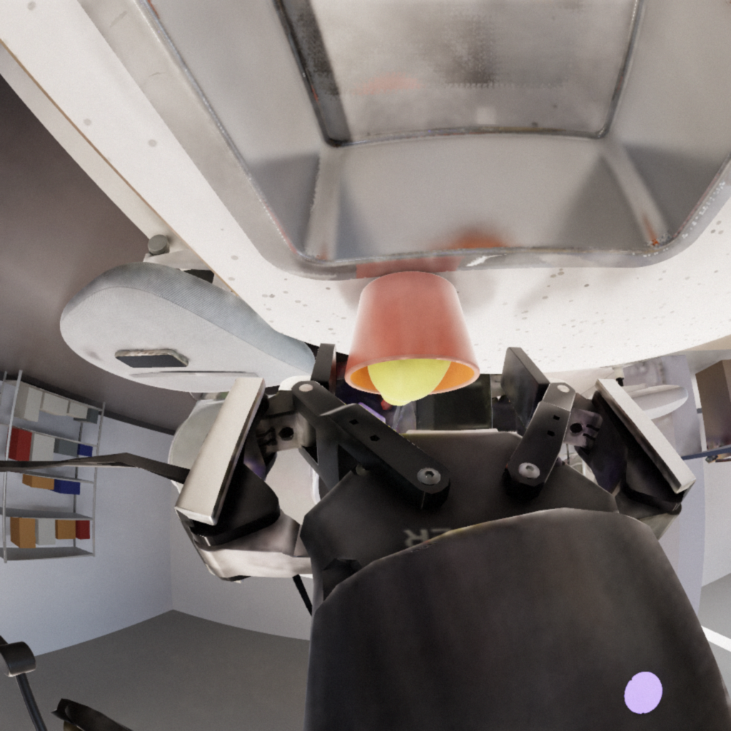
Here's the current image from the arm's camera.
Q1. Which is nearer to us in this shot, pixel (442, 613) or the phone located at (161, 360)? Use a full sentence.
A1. Looking at pixel (442, 613) and the phone located at (161, 360), what sits nearer the lens is pixel (442, 613).

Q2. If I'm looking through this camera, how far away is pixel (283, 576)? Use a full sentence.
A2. From where the picture was taken, pixel (283, 576) is about 3.0 inches away.

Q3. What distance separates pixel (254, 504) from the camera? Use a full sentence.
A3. The z-distance from the camera to pixel (254, 504) is 3.0 inches.

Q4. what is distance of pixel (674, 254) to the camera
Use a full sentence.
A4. Pixel (674, 254) lies at roughly 4.4 inches from the camera.

